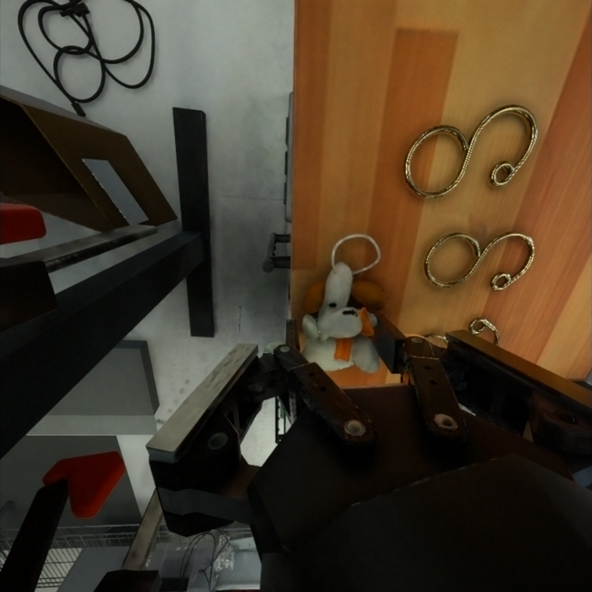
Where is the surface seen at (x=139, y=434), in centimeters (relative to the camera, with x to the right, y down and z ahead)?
(-61.5, 54.5, 100.6)

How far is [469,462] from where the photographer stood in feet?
0.22

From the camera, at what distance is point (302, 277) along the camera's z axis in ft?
0.54

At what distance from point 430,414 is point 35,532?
35.5 cm

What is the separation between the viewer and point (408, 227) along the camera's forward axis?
6.10 inches

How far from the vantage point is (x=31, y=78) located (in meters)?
0.56

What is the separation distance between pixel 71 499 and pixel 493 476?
367mm

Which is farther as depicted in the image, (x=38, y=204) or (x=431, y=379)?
(x=38, y=204)

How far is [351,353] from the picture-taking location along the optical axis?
157mm

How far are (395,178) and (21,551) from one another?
406 mm

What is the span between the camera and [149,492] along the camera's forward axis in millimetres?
1159

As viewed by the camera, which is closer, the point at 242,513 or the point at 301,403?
the point at 242,513

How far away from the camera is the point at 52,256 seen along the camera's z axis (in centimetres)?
11.9

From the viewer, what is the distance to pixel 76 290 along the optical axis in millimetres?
306

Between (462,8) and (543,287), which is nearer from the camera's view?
(462,8)

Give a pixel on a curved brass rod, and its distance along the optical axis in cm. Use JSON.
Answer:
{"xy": [476, 263], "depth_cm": 16.3}

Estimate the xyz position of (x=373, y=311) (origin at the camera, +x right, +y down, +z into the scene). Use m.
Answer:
(0.054, 0.011, 0.177)

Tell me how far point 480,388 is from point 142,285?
0.41m
